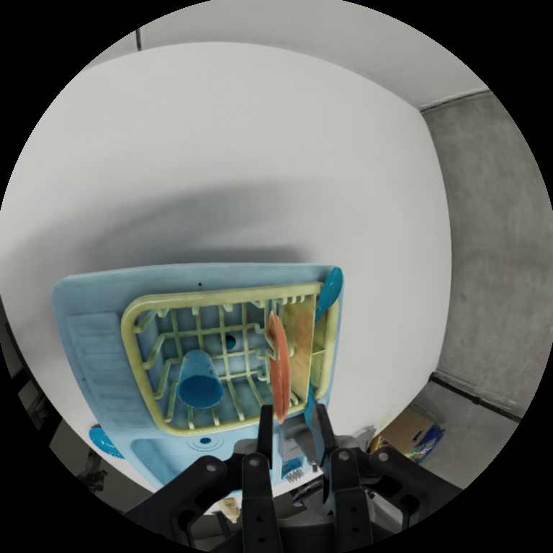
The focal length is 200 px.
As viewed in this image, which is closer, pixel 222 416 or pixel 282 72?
pixel 222 416

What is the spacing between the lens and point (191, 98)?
0.174 m

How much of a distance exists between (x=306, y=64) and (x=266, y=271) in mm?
443

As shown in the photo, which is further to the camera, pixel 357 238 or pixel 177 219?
pixel 357 238

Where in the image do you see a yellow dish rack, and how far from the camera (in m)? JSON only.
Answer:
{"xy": [293, 300], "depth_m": 0.155}

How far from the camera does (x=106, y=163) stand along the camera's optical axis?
148 mm

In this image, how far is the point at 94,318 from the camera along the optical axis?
95 mm

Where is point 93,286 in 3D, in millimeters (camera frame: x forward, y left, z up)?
(95, 128, -7)

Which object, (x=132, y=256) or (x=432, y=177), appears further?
(x=432, y=177)

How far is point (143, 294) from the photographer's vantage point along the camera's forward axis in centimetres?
11.2

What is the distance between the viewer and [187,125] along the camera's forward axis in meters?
0.182

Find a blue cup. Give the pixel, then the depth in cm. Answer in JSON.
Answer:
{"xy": [200, 381], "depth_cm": 17.3}

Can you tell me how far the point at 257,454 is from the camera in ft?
0.201

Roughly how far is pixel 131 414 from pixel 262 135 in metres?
0.358

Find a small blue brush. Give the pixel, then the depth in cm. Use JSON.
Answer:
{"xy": [292, 463], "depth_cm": 21.6}

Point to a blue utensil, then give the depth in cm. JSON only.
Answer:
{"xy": [332, 293], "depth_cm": 16.2}

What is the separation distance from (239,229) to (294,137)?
0.557ft

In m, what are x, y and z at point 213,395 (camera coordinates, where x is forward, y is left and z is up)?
(0.153, 0.059, -0.111)

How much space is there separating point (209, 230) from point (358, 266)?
25.0cm

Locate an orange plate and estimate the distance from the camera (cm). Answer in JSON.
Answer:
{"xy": [281, 402], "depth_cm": 15.4}

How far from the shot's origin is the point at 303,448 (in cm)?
15.2

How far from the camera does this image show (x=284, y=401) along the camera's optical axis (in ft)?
0.345
